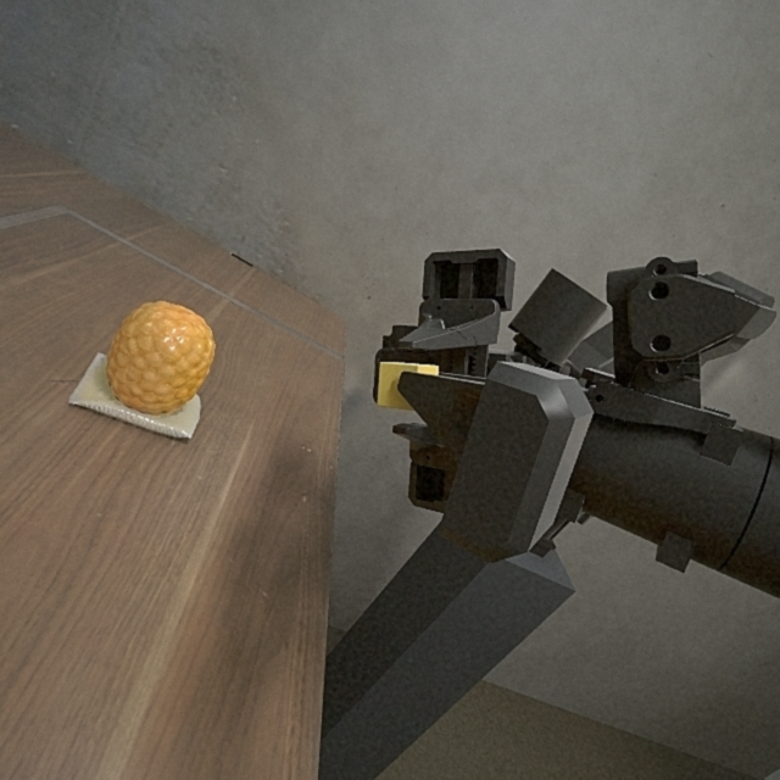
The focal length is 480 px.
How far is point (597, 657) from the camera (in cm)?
162.1
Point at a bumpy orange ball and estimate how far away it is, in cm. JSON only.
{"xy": [141, 360], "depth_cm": 40.3}
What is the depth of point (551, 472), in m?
0.141
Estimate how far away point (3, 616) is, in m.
0.264
